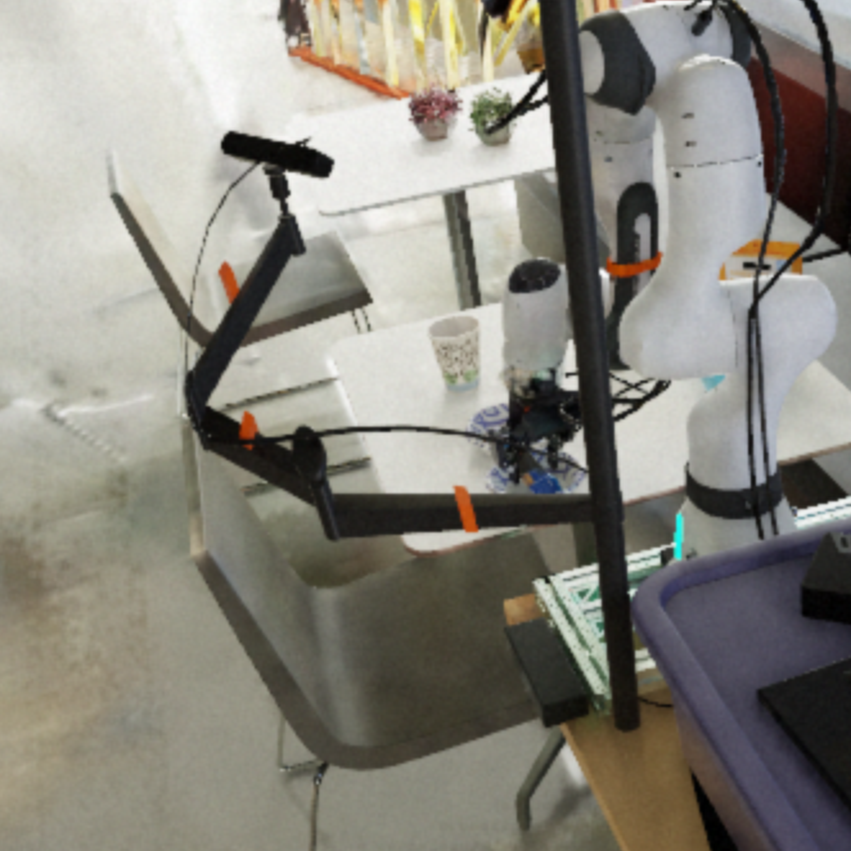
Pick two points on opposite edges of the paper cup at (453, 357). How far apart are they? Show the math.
True size ≈ 13.4 cm
Endpoints: (453, 316), (453, 395)
Size in the image = 395 - 316 = 79 px
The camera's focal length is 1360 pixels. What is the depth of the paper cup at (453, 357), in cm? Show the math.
Distance from the camera = focal length * true size / size in the image = 1360 * 13.4 / 79 = 230.7 cm
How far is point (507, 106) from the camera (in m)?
3.326
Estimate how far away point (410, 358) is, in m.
2.464
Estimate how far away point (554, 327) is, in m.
1.816
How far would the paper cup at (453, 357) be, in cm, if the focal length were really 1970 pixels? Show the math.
Distance from the camera = focal length * true size / size in the image = 1970 * 13.4 / 79 = 334.2 cm
